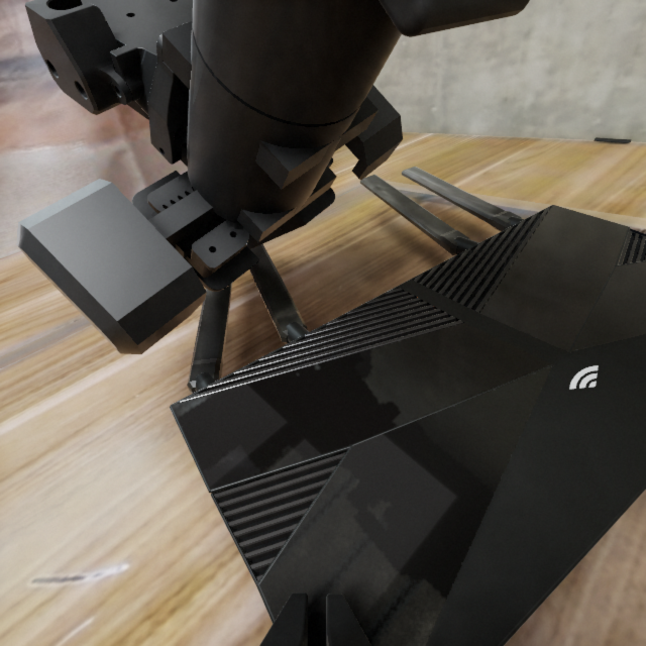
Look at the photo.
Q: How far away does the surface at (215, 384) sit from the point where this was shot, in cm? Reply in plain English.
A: In this image, the depth of the surface at (215, 384) is roughly 17.1 cm.
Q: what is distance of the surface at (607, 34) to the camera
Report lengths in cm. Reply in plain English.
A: From where the picture was taken, the surface at (607, 34) is about 41.7 cm away.
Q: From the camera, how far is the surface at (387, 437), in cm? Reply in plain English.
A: The camera sees the surface at (387, 437) at a depth of 13.7 cm.
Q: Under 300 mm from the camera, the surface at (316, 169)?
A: Yes.
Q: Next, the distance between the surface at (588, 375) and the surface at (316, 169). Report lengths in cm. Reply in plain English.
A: Going straight from the surface at (588, 375) to the surface at (316, 169) covers 12.6 cm.
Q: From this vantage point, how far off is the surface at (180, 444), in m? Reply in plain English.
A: The z-distance from the camera to the surface at (180, 444) is 0.193 m.
